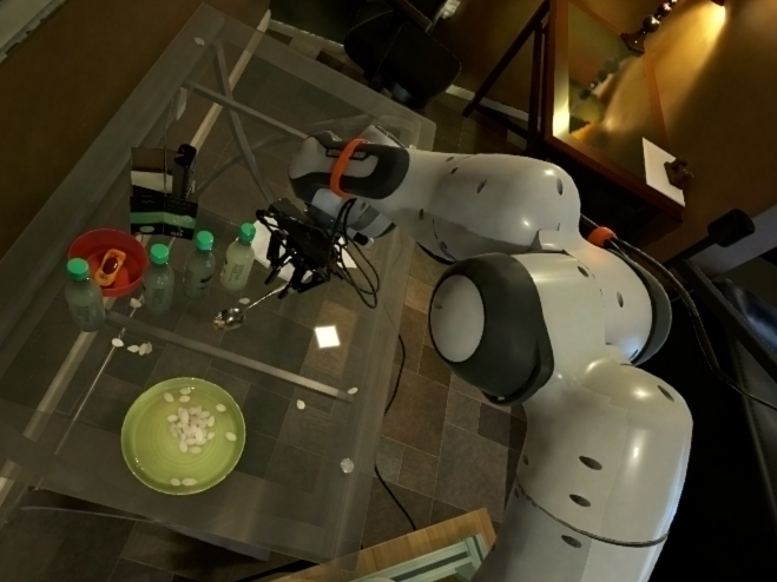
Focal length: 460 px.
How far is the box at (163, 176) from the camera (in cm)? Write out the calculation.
True size ≈ 19.3 cm
Edges: (163, 126), (163, 235)
Size in the image = 235 − 126 = 109 px
Distance = focal length × true size ÷ size in the image = 460 × 19.3 ÷ 109 = 81.4 cm
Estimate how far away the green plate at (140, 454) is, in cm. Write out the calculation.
True size ≈ 18.6 cm
Edges: (121, 435), (245, 435)
Size in the image = 245 − 121 = 124 px
Distance = focal length × true size ÷ size in the image = 460 × 18.6 ÷ 124 = 69.0 cm
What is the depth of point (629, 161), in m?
1.76
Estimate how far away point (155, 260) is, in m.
0.69
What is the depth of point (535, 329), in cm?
32.3
